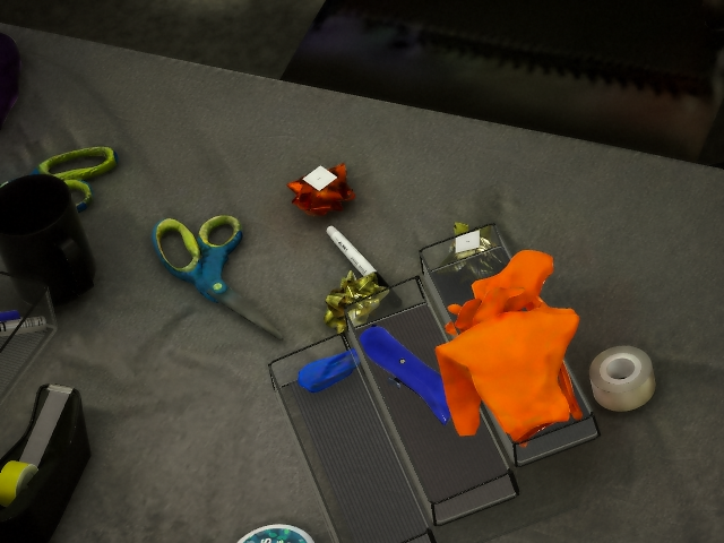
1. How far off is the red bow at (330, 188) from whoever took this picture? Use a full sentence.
The red bow at (330, 188) is at a depth of 2.75 metres.
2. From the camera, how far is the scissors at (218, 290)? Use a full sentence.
The scissors at (218, 290) lies at roughly 2.70 metres from the camera.
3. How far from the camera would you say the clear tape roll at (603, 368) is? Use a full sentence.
Along the camera's viewing axis, the clear tape roll at (603, 368) is 2.52 metres out.
